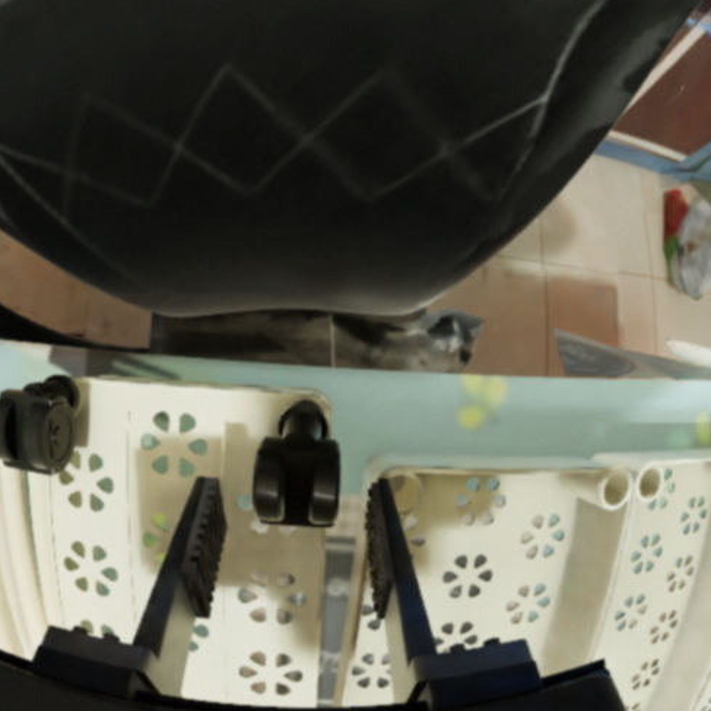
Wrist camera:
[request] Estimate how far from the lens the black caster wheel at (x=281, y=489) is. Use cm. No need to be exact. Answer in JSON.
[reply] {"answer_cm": 14}
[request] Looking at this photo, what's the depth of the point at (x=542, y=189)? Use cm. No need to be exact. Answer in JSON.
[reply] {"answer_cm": 23}
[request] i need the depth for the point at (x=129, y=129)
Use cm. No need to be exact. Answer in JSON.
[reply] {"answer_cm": 19}
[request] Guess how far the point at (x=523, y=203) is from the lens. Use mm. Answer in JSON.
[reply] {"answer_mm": 239}
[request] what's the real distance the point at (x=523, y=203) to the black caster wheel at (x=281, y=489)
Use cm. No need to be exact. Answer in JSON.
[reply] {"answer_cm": 21}
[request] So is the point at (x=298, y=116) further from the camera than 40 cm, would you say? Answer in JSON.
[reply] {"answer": false}
